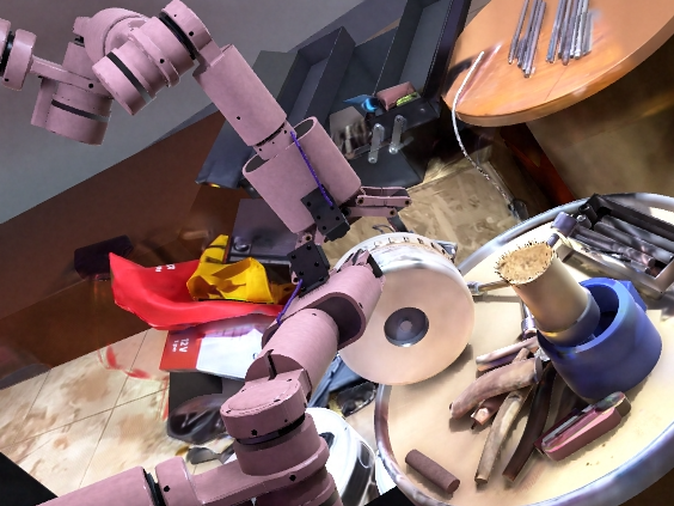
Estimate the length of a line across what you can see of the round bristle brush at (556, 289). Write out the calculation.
Physical size ≈ 4.7 cm
Edge pixels: (529, 310), (574, 277)
Size in pixels = √((574 − 529)² + (310 − 277)²) = 56 px
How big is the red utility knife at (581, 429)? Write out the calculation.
Physical size ≈ 8.3 cm
Edge pixels: (545, 452), (628, 400)
Size in pixels = √((628 − 545)² + (452 − 400)²) = 98 px
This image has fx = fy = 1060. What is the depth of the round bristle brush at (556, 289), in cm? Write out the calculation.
Depth = focal length × physical size / size in pixels = 1060 × 4.7 / 56 = 89.0 cm
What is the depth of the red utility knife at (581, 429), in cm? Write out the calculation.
Depth = focal length × physical size / size in pixels = 1060 × 8.3 / 98 = 89.8 cm
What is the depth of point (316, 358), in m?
0.754
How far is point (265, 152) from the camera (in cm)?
102.1
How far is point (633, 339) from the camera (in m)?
0.909
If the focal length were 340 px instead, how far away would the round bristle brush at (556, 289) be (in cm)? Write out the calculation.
Depth = focal length × physical size / size in pixels = 340 × 4.7 / 56 = 28.5 cm
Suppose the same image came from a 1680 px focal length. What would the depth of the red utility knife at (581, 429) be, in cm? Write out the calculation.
Depth = focal length × physical size / size in pixels = 1680 × 8.3 / 98 = 142.3 cm
